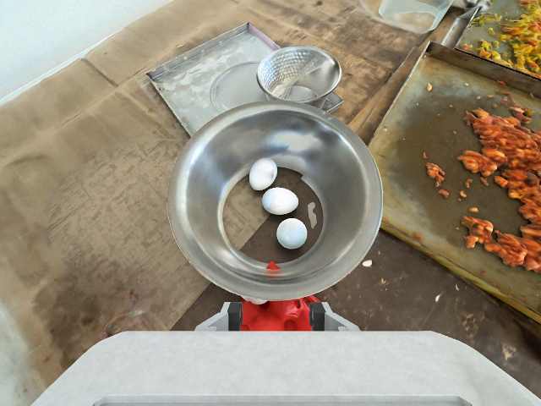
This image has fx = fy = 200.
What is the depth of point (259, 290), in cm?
19.2
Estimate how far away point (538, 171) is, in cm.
33.9
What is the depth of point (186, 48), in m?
0.52
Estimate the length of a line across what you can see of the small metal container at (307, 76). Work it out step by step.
Real size ≈ 15.3 cm
Opposite edges: (257, 68), (339, 81)
Size in the image = √((339 - 257)² + (81 - 68)²) = 83 px
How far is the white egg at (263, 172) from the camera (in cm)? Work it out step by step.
Real size ≈ 5.5 cm
Opposite edges: (251, 185), (274, 162)
Size in the image = √((274 - 251)² + (185 - 162)²) = 33 px
Depth = focal length · real size / size in the image = 200 · 5.5 / 33 = 33.3 cm
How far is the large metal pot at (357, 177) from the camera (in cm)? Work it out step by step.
Real size ≈ 24.4 cm
Opposite edges: (166, 200), (383, 200)
Size in the image = 383 - 166 = 217 px
Depth = focal length · real size / size in the image = 200 · 24.4 / 217 = 22.5 cm
